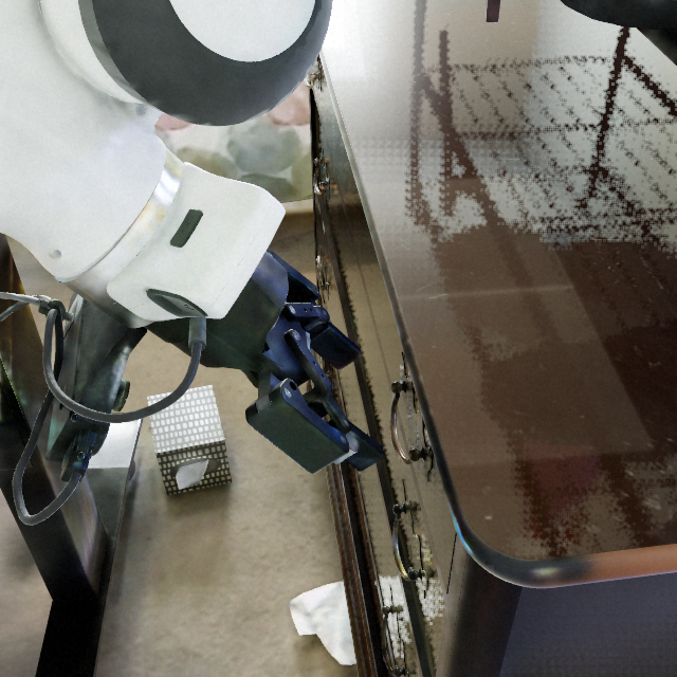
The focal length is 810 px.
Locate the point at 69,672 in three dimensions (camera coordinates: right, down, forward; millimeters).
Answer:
(-332, 411, 994)

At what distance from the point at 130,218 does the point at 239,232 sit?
0.178 feet

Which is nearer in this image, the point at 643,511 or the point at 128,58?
the point at 128,58

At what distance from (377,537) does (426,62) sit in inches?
19.08

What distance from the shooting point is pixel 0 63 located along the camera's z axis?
1.094ft

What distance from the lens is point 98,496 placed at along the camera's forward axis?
1.187m

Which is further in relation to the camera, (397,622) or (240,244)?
(397,622)

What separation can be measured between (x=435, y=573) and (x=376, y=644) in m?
0.497

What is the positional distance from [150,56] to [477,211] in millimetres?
334

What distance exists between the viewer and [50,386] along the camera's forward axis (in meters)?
0.424

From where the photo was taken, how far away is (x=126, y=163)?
376mm

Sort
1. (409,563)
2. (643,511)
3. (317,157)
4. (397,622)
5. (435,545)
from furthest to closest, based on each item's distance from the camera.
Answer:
(317,157) > (397,622) > (409,563) > (435,545) > (643,511)

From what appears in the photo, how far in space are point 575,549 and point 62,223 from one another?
28.0 cm

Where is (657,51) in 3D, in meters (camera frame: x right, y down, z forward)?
(0.310, -0.279, 0.785)

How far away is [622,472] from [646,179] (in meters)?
0.293

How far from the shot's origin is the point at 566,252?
543 mm

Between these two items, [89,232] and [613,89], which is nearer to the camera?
[89,232]

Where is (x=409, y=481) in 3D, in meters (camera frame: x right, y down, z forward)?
(0.057, 0.113, 0.639)

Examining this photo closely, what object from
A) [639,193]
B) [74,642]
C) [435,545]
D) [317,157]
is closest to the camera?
[435,545]

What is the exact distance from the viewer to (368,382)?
0.835 m

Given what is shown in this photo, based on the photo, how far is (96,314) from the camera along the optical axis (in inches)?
18.10

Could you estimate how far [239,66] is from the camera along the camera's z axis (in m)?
0.297

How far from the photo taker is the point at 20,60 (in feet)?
1.115
